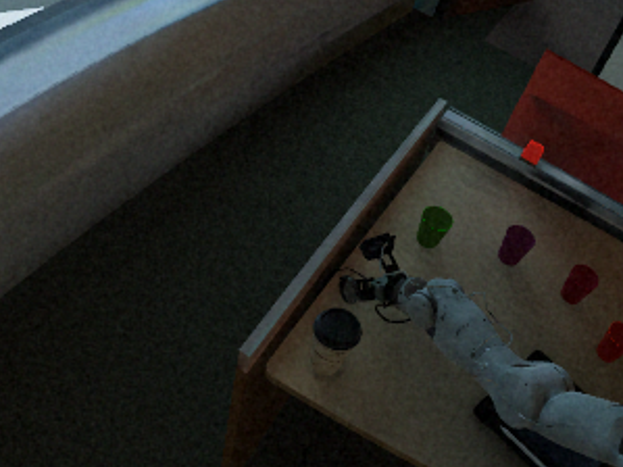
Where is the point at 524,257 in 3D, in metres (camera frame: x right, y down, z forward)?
(0.551, 0.065, 1.720)

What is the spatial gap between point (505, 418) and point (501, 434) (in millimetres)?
326

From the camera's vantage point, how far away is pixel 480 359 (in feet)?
3.766

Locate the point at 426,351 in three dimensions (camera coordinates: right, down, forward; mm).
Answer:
(248, 260, 1476)

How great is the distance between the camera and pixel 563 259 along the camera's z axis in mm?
1743

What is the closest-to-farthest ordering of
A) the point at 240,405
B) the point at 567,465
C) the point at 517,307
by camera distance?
the point at 567,465
the point at 240,405
the point at 517,307

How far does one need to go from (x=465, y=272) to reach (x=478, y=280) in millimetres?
37

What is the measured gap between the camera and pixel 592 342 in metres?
1.573

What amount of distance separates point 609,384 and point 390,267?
623mm

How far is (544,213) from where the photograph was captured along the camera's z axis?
184.7cm

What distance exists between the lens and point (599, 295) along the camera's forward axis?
168.2cm

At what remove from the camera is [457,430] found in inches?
53.49

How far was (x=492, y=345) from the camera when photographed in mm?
1157

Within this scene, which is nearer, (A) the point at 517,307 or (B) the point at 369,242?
(B) the point at 369,242

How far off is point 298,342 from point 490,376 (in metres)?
0.457

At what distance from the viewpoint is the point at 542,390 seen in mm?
1022

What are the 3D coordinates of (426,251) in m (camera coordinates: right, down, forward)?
(0.282, 0.044, 1.669)

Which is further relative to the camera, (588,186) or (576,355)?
(588,186)

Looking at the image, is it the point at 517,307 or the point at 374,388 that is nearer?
the point at 374,388

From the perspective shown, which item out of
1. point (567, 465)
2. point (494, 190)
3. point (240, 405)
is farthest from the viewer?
point (494, 190)

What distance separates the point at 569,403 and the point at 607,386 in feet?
2.025

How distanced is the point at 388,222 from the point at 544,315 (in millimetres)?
455

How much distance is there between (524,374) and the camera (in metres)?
1.037
